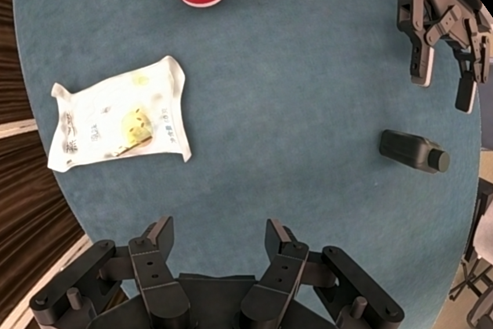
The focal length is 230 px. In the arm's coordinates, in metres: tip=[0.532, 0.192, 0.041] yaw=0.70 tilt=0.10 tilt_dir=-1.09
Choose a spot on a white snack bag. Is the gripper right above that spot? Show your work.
White snack bag: pixel (133, 101)
Spot straight below the gripper: (223, 182)
Gap right in the image ≈ -0.088 m
Gap up in the image ≈ 0.091 m
Image right, in the arm's axes = (cos(yaw), sin(yaw)) = (cos(0.70), sin(0.70)) = (0.765, 0.644)
Image up, in the arm's axes = (-sin(yaw), cos(yaw)) = (-0.644, 0.765)
Move = gap right * image right + gap up * image up = -0.088 * (0.765, 0.644) + 0.091 * (-0.644, 0.765) = (-0.126, 0.013) m
Goal = tip + move = (0.532, 0.192) + (-0.126, 0.013) = (0.406, 0.205) m
Length of the move = sqrt((-0.126)^2 + 0.013^2) = 0.127 m
Lined up (within 0.02 m)? 0.127 >= 0.02, so no
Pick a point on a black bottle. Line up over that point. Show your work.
Black bottle: pixel (428, 151)
Spot straight below the gripper: (223, 182)
Gap right in the image ≈ 0.203 m
Gap up in the image ≈ 0.067 m
Image right, in the arm's axes = (cos(yaw), sin(yaw)) = (cos(0.70), sin(0.70)) = (0.765, 0.644)
Image up, in the arm's axes = (-sin(yaw), cos(yaw)) = (-0.644, 0.765)
Move = gap right * image right + gap up * image up = 0.203 * (0.765, 0.644) + 0.067 * (-0.644, 0.765) = (0.112, 0.182) m
Goal = tip + move = (0.532, 0.192) + (0.112, 0.182) = (0.644, 0.374) m
Length of the move = sqrt(0.112^2 + 0.182^2) = 0.214 m
Lined up before the move (within 0.02 m)? 0.214 >= 0.02, so no
